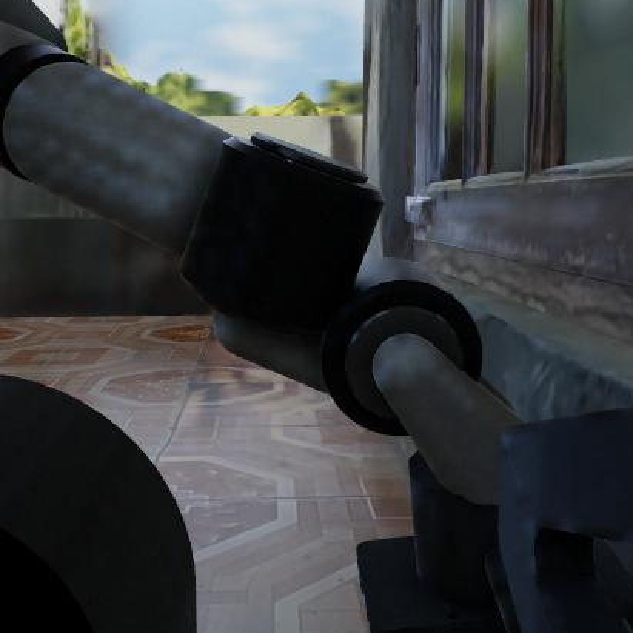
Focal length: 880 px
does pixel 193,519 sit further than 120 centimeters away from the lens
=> No.
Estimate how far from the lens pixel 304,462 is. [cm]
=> Roughly 107.7 centimeters.
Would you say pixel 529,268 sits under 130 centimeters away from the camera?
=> Yes.
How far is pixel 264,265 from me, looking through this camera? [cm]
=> Roughly 29.7 centimeters.
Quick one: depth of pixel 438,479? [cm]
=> Roughly 33.8 centimeters.
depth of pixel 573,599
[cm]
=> Roughly 8.7 centimeters.
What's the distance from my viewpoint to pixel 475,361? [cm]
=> Roughly 31.6 centimeters.
